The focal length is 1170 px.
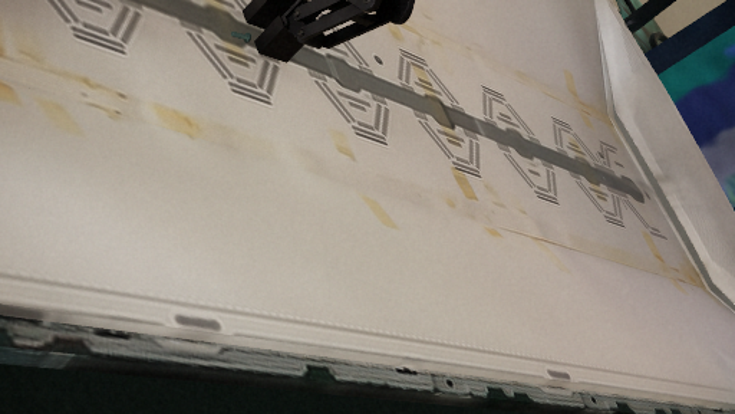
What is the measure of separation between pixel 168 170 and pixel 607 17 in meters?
0.607

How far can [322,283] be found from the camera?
43.3 cm

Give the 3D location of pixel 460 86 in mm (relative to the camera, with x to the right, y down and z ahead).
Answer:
(57, -74, 725)

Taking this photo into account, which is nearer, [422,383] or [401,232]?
[422,383]

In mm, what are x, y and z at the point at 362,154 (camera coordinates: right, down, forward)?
(-2, -26, 577)

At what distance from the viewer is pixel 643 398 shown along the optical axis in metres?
0.574

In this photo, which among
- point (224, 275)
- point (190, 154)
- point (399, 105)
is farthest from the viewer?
point (399, 105)

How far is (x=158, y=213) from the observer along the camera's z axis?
1.309ft

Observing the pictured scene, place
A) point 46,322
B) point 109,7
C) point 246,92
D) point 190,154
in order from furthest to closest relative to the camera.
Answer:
1. point 246,92
2. point 109,7
3. point 190,154
4. point 46,322

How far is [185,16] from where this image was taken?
1.748 feet

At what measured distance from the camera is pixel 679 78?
1.115 meters

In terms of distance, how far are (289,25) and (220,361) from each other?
223 millimetres

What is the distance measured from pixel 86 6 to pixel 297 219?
0.403 ft

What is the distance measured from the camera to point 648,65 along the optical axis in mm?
941

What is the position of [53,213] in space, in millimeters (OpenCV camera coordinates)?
(-95, 2, 355)

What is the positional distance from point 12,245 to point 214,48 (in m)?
0.226

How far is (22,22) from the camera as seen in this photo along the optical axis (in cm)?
44.1

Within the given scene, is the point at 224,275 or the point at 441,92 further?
the point at 441,92

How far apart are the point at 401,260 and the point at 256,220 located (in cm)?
8.4

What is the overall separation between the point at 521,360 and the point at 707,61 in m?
0.694

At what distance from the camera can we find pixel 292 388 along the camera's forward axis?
0.391m

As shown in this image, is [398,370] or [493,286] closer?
[398,370]

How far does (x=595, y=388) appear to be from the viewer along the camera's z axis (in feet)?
1.759
